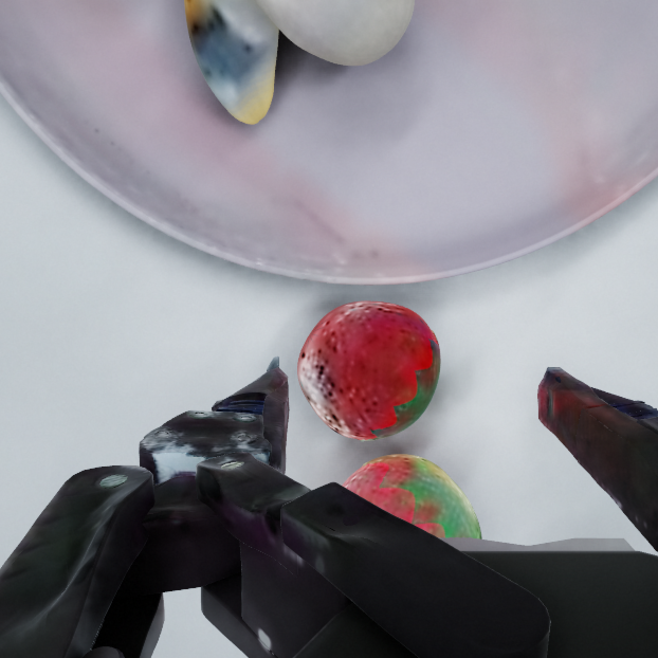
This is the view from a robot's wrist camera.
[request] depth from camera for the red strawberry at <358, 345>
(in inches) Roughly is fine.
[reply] Close to 7 inches.
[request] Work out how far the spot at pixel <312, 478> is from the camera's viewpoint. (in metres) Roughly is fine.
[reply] I'd say 0.23 metres.
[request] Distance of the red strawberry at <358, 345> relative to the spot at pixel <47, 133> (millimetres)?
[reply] Around 113 millimetres.
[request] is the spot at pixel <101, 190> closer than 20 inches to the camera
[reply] yes
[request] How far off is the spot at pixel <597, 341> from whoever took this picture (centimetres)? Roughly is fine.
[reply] Estimated at 22 centimetres.
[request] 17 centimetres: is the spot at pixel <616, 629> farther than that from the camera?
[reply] no
